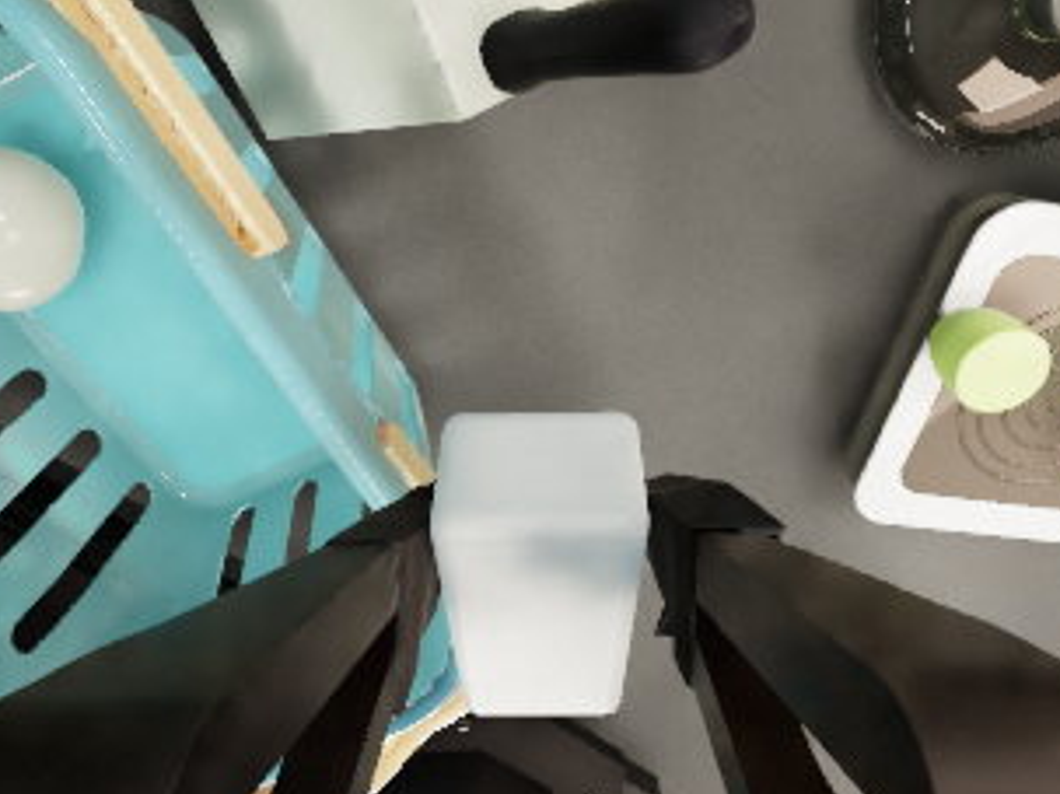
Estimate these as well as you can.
Operator: Who's closer to the camera, the white rounded block at <505, 550> or the teal basket?
[a] the teal basket
[b] the white rounded block
Robot: b
Operator: Give your best guess for how wide the white rounded block at <505, 550> is.
[a] 2.9 cm
[b] 5.2 cm
Robot: a
